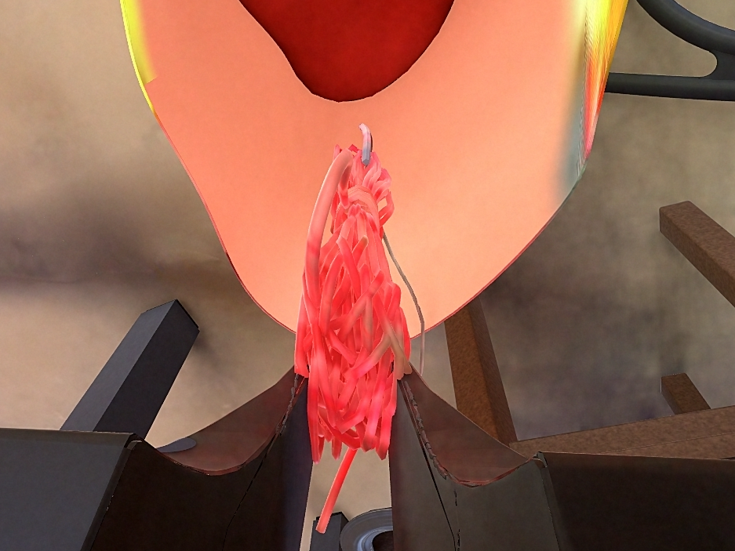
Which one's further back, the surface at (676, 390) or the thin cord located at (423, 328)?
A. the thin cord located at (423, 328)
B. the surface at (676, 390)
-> B.
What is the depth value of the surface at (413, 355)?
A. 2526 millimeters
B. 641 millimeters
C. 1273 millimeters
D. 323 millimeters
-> B.
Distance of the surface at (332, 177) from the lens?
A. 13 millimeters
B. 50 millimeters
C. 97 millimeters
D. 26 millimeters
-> C.
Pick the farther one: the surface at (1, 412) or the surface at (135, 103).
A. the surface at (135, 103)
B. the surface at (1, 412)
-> B.
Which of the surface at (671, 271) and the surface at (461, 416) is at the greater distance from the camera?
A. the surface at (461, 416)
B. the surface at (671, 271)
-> B.
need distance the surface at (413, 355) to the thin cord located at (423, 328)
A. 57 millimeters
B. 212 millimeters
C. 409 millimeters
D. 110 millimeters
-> C.
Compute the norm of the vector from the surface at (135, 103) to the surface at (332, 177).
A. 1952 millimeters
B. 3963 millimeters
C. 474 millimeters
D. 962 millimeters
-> C.
